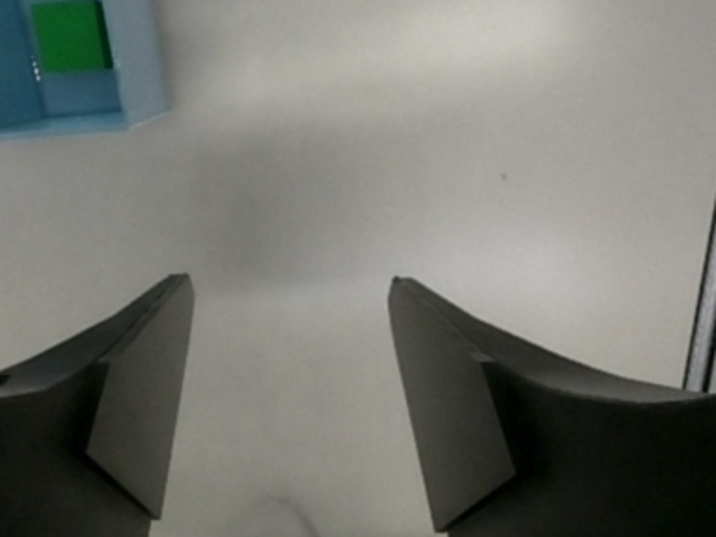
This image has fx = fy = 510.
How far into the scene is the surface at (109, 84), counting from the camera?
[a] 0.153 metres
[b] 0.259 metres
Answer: [b]
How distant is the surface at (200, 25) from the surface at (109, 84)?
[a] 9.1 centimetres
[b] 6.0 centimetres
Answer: [b]
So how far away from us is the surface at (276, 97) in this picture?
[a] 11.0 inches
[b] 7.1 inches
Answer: [a]
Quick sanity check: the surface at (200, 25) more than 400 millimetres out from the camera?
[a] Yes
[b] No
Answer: [b]
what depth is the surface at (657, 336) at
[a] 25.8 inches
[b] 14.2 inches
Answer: [b]
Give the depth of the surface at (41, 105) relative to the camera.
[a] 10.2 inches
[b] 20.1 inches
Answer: [a]
